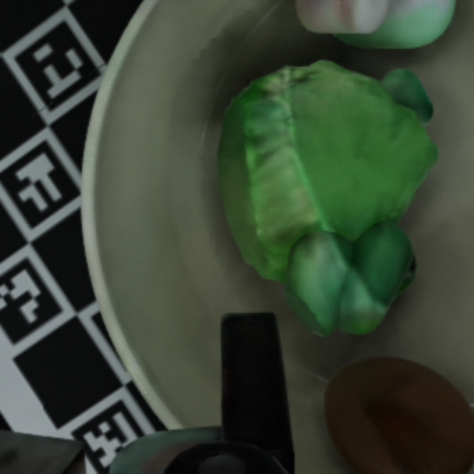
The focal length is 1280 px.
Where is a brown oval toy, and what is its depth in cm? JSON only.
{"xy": [417, 455], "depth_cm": 24.6}
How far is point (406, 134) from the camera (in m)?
0.256
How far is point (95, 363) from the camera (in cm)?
30.1
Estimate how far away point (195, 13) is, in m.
0.259
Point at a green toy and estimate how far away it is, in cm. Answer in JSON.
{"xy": [284, 191], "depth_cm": 25.3}
